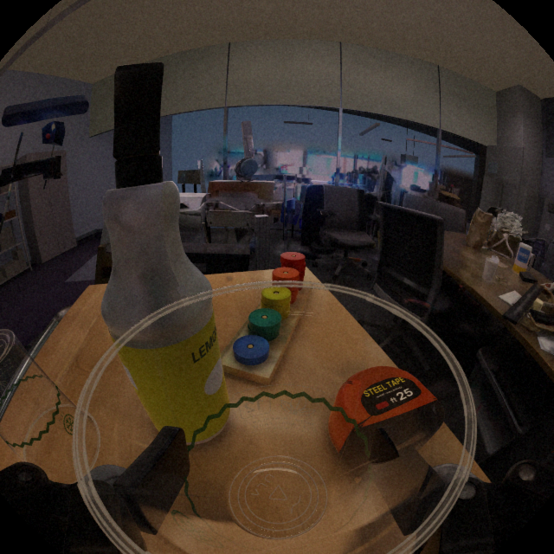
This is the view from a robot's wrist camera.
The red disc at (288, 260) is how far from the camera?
Roughly 13.7 in.
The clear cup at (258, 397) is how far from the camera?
Roughly 3.9 in.
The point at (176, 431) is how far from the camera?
Roughly 2.6 in.
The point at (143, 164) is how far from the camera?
Roughly 3.5 in.
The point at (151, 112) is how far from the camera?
Roughly 3.2 in.
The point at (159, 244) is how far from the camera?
Roughly 4.0 in.
